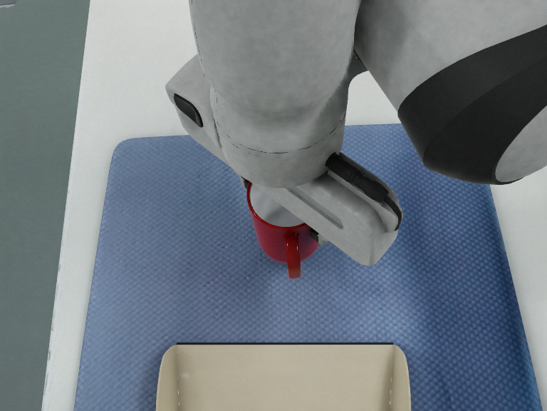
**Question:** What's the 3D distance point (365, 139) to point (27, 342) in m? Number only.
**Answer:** 1.042

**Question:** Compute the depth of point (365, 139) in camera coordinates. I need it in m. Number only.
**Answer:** 0.645

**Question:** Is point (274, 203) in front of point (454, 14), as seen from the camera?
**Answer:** no

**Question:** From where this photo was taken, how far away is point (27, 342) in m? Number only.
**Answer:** 1.314

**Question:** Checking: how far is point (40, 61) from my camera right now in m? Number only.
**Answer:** 1.704

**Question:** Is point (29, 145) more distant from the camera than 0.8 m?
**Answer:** yes

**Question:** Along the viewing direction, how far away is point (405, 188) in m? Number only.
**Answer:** 0.613

